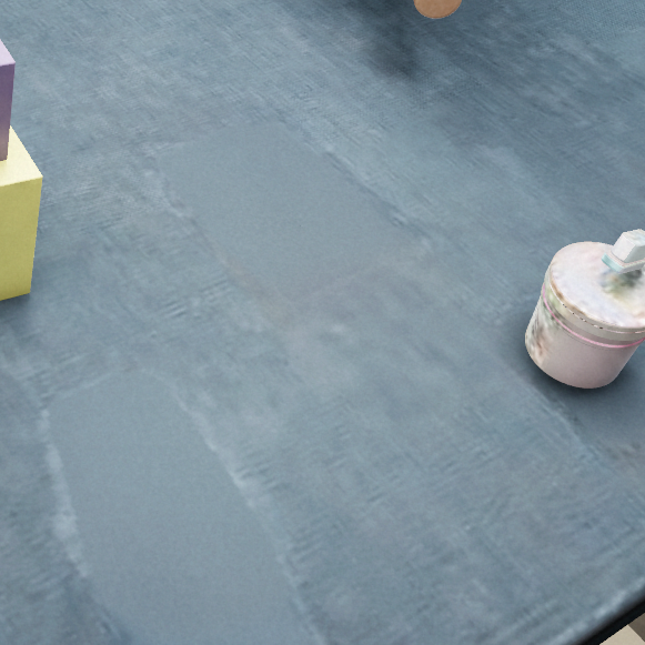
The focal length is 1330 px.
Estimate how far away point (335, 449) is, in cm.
56.2
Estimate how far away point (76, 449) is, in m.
0.54
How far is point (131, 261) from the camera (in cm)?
62.2
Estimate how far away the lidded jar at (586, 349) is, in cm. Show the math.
Physical size: about 4.6 cm
Endpoints: (530, 322), (623, 367)
Apparent size = sqrt((623 - 530)^2 + (367 - 322)^2) = 103 px
Depth = focal length * physical size / apparent size = 1330 * 4.6 / 103 = 59.4 cm
